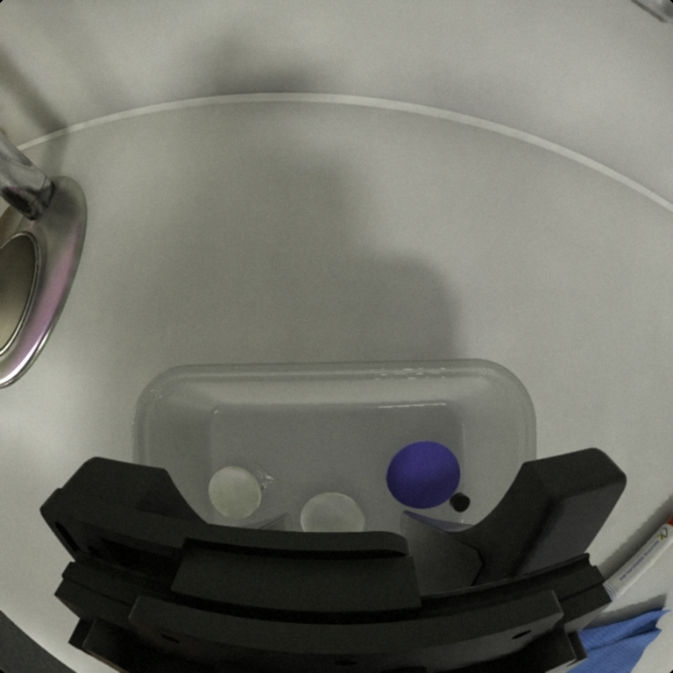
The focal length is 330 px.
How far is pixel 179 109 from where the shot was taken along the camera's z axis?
229mm

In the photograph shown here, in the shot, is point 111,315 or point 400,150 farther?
point 400,150

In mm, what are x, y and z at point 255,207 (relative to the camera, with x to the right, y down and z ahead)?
(-54, -85, 200)

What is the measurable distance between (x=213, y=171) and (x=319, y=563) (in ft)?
0.811

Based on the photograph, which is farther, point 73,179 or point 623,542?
point 73,179

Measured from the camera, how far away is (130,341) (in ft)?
0.600

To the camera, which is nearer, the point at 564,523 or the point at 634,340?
the point at 564,523

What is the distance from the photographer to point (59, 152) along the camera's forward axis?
0.763 feet

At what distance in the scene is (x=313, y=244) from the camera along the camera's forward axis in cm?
19.3

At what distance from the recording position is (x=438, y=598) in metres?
0.031

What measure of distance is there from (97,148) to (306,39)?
0.742ft

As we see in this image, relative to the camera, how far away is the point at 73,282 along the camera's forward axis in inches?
7.63

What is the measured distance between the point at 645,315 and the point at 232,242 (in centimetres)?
31.7

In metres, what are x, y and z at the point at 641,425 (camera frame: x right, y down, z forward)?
(0.226, 0.066, 0.161)

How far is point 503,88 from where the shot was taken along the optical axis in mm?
173

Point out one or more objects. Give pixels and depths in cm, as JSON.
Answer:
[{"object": "white disc", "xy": [234, 497], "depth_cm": 15.4}, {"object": "white marker", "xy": [608, 585], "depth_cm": 12.6}]

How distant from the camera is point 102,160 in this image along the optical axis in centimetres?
22.1

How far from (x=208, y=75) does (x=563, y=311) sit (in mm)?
330
